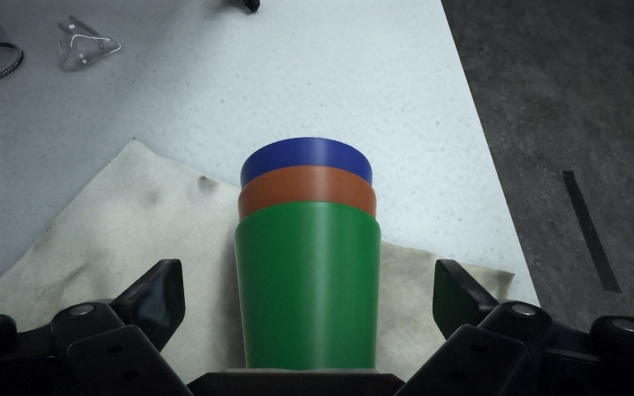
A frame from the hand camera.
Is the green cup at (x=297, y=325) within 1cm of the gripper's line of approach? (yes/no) No
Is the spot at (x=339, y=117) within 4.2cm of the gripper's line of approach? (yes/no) No
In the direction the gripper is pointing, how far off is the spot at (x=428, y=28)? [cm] 32.5cm from the fingertips.
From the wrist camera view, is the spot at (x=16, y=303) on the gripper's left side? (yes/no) Yes
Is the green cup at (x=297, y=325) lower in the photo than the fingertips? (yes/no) Yes.
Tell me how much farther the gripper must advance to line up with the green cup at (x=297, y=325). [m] Around 0.005m to go.
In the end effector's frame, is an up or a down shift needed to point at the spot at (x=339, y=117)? To aim directly at the spot at (x=339, y=117), the end effector must shift, in its own frame, up.
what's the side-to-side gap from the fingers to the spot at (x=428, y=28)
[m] About 0.128m to the right, I think.
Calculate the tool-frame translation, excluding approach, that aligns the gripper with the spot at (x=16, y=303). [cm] Move the gripper 17.2cm to the left and 4.7cm down.
